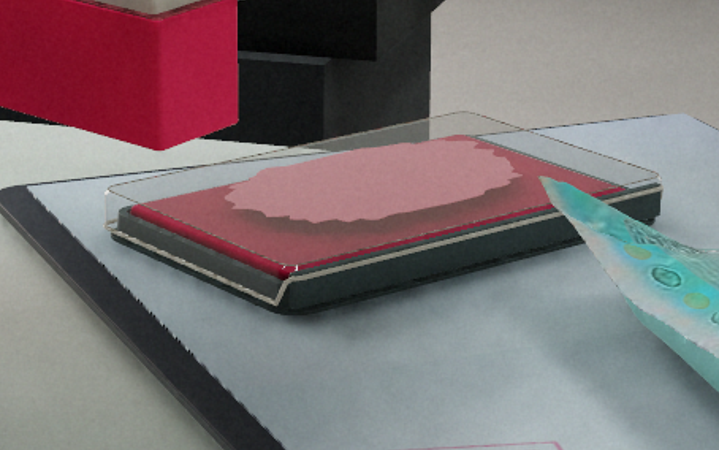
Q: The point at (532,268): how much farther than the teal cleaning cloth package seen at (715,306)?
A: The point at (532,268) is 10.2 cm farther back.
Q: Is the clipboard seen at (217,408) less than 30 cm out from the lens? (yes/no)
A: No.
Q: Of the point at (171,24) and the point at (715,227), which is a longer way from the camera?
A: The point at (715,227) is farther.
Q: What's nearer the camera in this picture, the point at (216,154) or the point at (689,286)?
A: The point at (689,286), I think.
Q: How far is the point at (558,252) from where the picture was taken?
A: Roughly 67.0 cm.
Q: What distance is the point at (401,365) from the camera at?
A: It's about 59.5 cm away.
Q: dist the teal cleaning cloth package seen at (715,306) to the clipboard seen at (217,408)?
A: They're about 10.9 cm apart.
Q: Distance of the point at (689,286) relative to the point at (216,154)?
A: approx 22.9 cm
